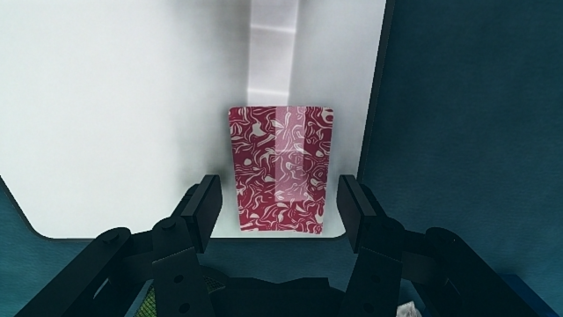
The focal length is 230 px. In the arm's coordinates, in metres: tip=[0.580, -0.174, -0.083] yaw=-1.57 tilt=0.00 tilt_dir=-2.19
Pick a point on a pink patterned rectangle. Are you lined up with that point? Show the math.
Pink patterned rectangle: at (300, 152)
Spot straight below the gripper: (279, 178)
Offset right in the picture ≈ 0.013 m
Offset up in the picture ≈ 0.018 m
Picture right, in the arm's axes = (cos(yaw), sin(yaw)) = (cos(-1.57), sin(-1.57)) = (0.001, -1.000)
Picture up, in the arm's axes = (-sin(yaw), cos(yaw)) = (1.000, 0.001)
Move = offset right · picture right + offset up · picture up = 0.013 · (0.001, -1.000) + 0.018 · (1.000, 0.001) = (0.018, -0.013) m
New position = tip + move = (0.580, -0.174) + (0.018, -0.013) = (0.598, -0.187) m
Length of the move = √(0.018² + (-0.013)²) = 0.022 m
Lined up (within 0.02 m)? 0.022 ≥ 0.02, so no
